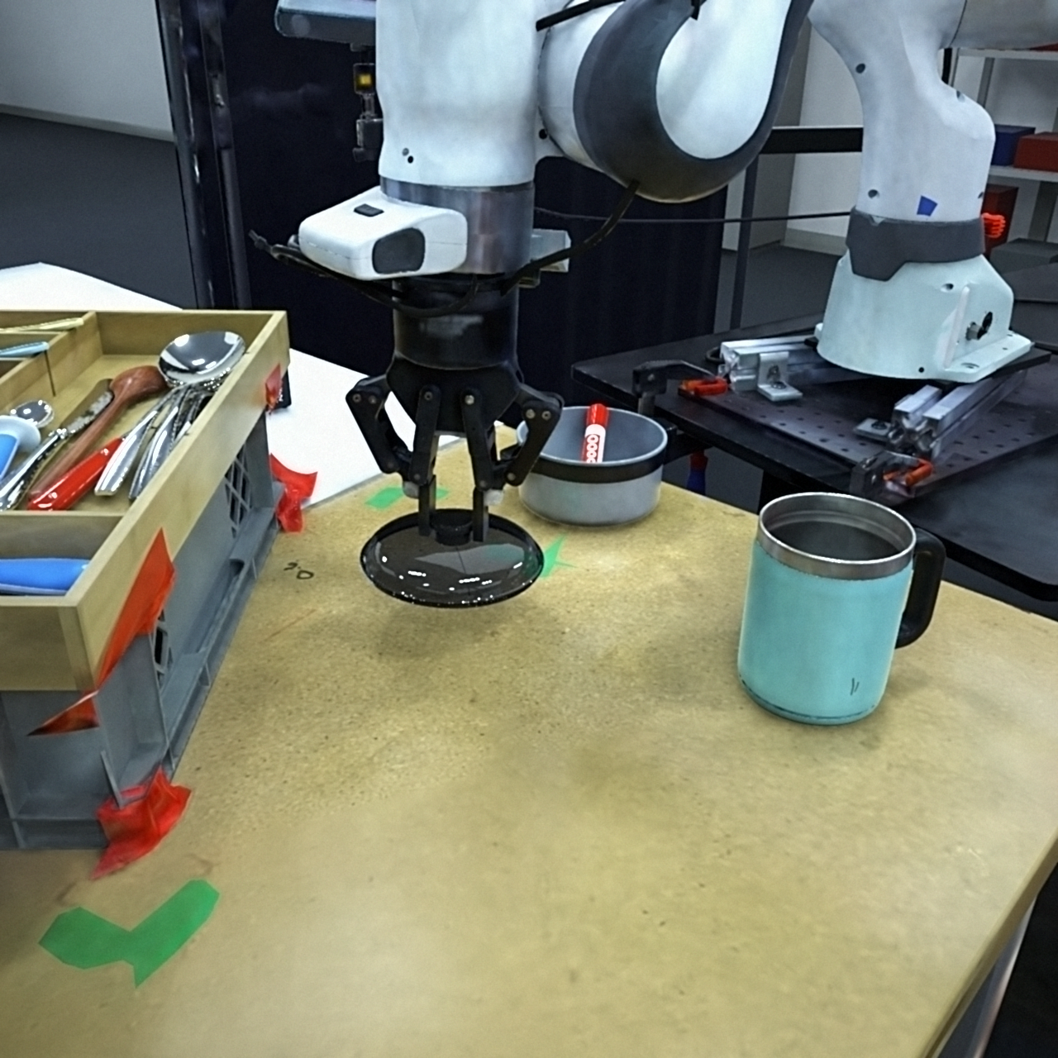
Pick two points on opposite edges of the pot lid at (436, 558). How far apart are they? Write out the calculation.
Actual size ~ 12.2 cm
Edges: (359, 558), (543, 558)
Size in the image = 543 - 359 = 184 px
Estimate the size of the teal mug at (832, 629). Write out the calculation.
Actual size ~ 13.9 cm
Edges: (812, 724), (860, 498)
Size in the image = sqrt((860 - 812)**2 + (724 - 498)**2) = 231 px
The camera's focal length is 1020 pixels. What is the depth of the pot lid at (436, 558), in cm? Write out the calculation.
Distance = focal length * actual size / size in the image = 1020 * 12.2 / 184 = 67.6 cm
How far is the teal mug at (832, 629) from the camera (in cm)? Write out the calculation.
Distance = focal length * actual size / size in the image = 1020 * 13.9 / 231 = 61.4 cm
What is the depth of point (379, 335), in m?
2.090
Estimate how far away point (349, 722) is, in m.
0.604
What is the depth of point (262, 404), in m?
0.735
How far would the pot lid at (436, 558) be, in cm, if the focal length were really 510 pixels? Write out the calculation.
Distance = focal length * actual size / size in the image = 510 * 12.2 / 184 = 33.8 cm
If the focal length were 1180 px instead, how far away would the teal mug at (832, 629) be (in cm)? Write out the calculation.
Distance = focal length * actual size / size in the image = 1180 * 13.9 / 231 = 71.0 cm
